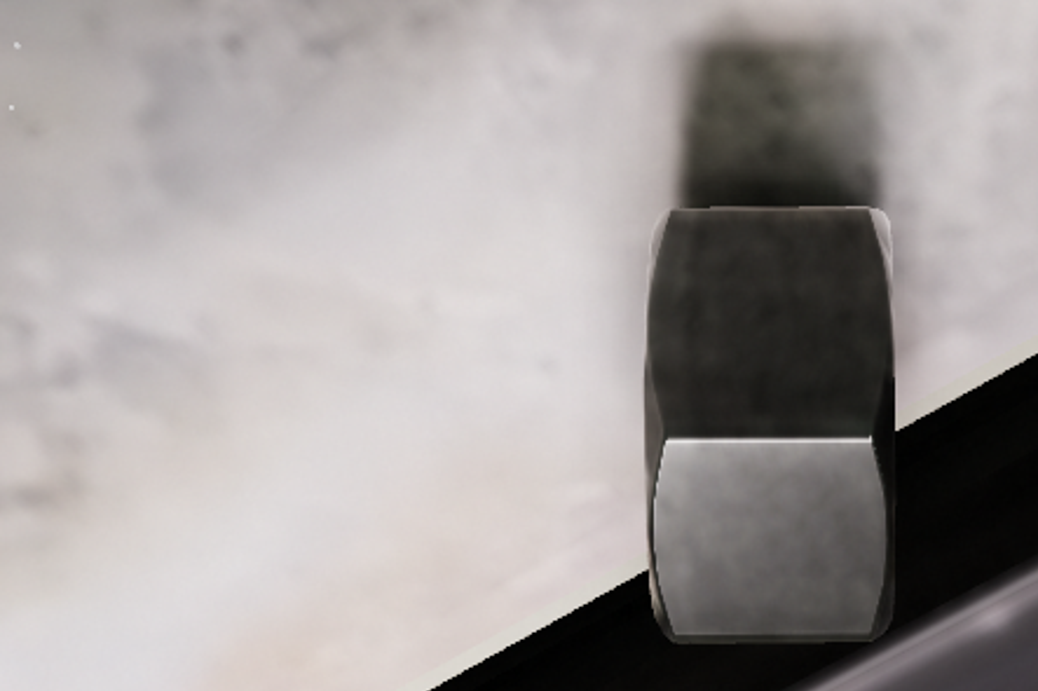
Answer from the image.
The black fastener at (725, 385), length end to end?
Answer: around 2.0 cm
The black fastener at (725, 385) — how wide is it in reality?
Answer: around 1.1 cm
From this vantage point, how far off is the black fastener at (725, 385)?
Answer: around 11.1 cm
